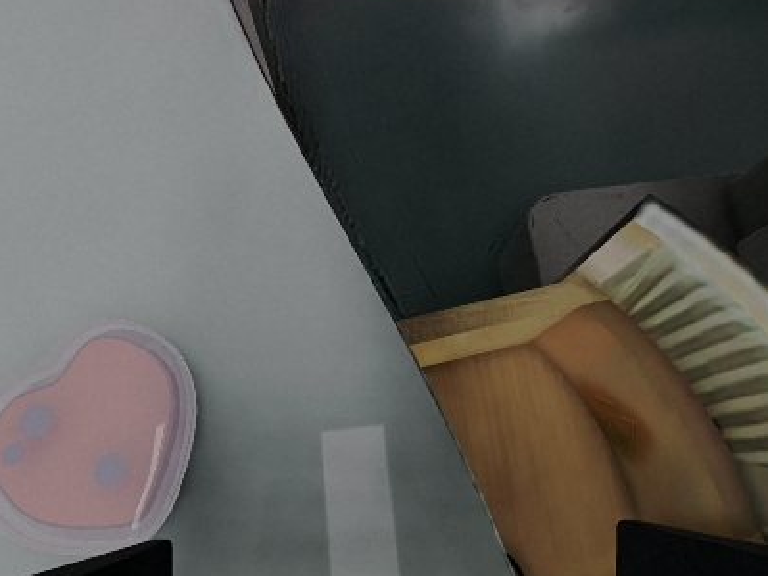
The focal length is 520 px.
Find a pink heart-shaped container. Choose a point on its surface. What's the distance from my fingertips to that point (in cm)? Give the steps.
Where the fingertips would meet: pixel (394, 570), depth: about 8.3 cm
Pink heart-shaped container: pixel (81, 425), depth: about 12.3 cm
Ahead = object depth - fingertip depth = 12.3 - 8.3 = 4.0 cm
Right of the fingertips: about -7.2 cm
Down from the fingertips: about -1.0 cm
Total distance = sqrt(ahead^2 + right^2 + down^2) = sqrt(4.0^2 + (-7.2)^2 + (-1.0)^2) = 8.3 cm
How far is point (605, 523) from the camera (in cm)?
33.9
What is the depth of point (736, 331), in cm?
22.3
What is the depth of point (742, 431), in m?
0.247
